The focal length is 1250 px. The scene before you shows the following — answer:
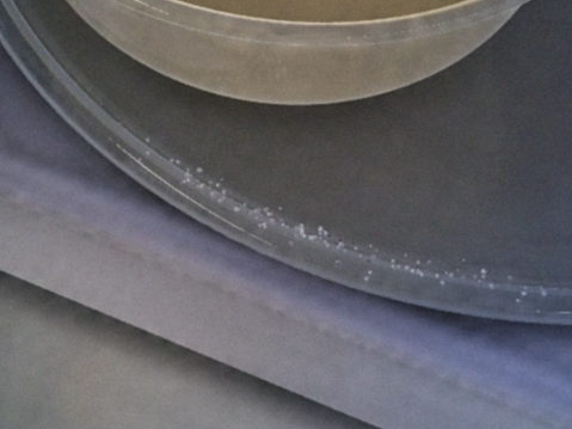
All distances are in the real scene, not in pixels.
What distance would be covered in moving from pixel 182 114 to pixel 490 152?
0.062 m

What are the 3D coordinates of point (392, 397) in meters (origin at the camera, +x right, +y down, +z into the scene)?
(0.020, 0.035, 0.242)

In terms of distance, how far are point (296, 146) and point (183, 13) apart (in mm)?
65

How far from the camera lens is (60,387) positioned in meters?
0.277

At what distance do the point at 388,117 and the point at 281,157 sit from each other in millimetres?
24

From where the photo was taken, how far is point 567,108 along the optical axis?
0.258m

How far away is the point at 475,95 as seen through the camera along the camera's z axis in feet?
0.847

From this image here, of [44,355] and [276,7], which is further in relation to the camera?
[44,355]

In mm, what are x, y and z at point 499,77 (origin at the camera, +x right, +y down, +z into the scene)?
(44, -29, 261)

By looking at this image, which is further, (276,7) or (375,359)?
(276,7)

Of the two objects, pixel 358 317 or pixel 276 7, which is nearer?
pixel 358 317

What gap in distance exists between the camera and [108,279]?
0.820 ft

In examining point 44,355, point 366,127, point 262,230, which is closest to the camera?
point 262,230

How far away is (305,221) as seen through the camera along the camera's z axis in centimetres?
23.7

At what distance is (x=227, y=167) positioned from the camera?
9.57 inches

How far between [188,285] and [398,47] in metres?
0.063

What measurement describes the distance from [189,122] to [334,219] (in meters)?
0.036

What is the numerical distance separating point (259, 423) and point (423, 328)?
56 mm

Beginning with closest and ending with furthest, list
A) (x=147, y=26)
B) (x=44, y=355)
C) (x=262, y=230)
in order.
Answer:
(x=147, y=26), (x=262, y=230), (x=44, y=355)

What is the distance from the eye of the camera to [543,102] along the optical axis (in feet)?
0.848

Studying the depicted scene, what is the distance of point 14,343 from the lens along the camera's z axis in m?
0.281

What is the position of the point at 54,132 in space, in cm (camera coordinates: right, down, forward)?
(-4.8, -1.7, 25.8)

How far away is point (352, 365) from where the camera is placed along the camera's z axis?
237mm
